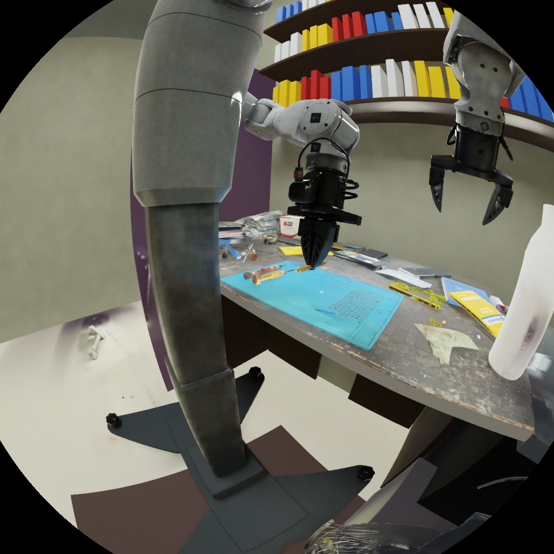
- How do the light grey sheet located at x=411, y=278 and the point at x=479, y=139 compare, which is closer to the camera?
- the point at x=479, y=139
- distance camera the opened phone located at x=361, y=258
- 61.9cm
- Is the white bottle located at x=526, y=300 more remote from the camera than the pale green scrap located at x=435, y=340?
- no
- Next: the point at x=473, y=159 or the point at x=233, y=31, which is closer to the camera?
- the point at x=233, y=31
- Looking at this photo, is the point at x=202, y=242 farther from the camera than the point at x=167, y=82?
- yes
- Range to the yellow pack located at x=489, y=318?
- 28.6cm
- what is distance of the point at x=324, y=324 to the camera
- 31.0cm
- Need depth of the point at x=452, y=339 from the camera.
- 25.0cm
